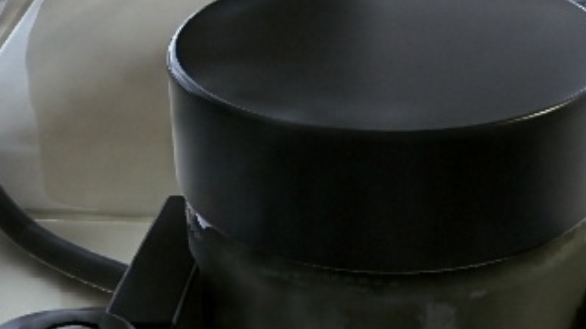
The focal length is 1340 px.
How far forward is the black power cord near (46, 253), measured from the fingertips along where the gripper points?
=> about 15.1 centimeters
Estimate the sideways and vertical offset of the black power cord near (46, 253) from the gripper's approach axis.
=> left by 8.7 centimeters, down by 6.1 centimeters
